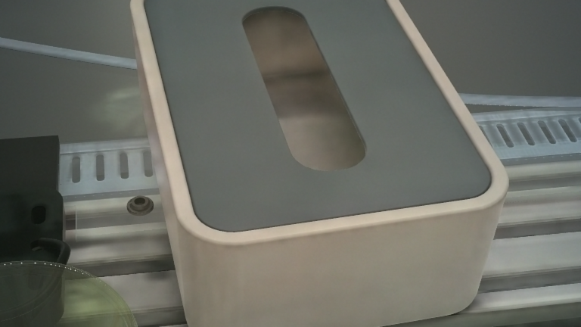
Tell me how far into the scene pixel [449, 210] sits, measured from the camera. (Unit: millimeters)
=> Pixel [449, 210] sits about 338 mm away.
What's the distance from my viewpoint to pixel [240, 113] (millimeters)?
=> Pixel [240, 113] sits about 378 mm away.
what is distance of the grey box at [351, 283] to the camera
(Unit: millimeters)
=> About 350 mm from the camera.
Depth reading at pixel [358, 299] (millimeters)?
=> Maybe 358 mm.
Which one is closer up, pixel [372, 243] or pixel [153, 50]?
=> It's pixel [372, 243].
